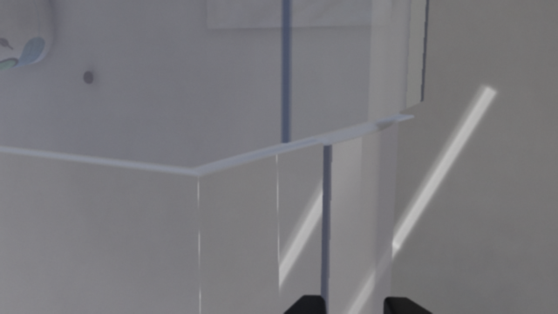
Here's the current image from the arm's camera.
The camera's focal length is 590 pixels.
In camera coordinates, pixel (503, 159) has a depth of 27 cm.
The z-distance from the camera to pixel (453, 115) is 27 cm.
Taking depth into account, pixel (434, 90) and pixel (503, 159) are 4 cm apart.
The direct distance between pixel (499, 133) and pixel (510, 270) works out to 7 cm.
As far as I can tell, pixel (496, 2) is 26 cm from the camera.
